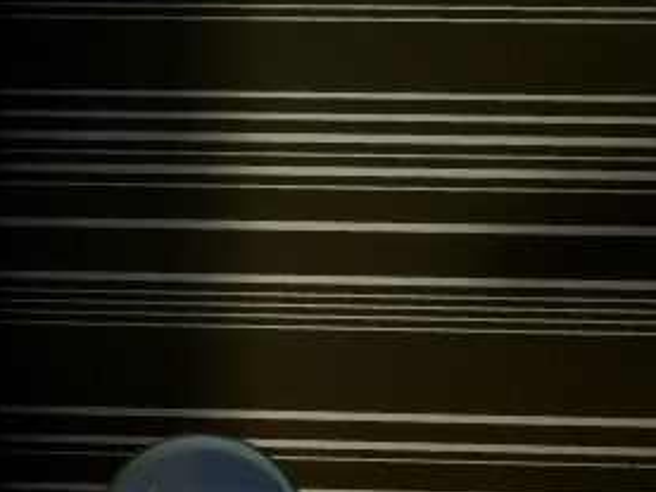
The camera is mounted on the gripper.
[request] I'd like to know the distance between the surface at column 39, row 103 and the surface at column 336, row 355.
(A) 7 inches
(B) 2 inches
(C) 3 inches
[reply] A
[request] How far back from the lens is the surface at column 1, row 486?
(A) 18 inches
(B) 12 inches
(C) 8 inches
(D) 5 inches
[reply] B
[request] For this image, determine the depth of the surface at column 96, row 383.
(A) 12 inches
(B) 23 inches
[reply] A
